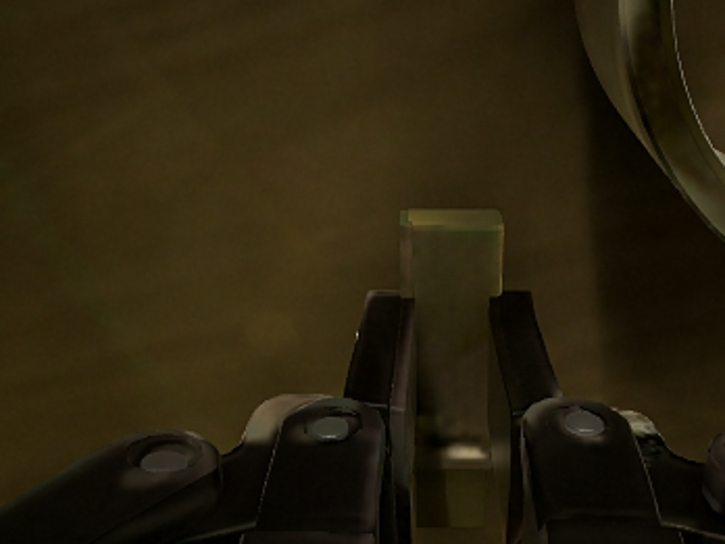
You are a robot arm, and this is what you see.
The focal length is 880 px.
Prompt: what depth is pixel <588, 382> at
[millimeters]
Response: Pixel <588, 382> sits about 170 mm away.

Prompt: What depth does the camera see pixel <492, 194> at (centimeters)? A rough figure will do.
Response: It's 16 cm away.

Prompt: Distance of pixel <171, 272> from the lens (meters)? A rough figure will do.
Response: 0.17 m, roughly.

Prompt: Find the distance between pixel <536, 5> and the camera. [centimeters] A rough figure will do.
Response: About 14 cm from the camera.

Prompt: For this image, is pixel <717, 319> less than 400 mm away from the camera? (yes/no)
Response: yes

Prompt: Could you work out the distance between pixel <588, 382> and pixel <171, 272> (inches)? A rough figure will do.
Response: Best guess: 3 in.

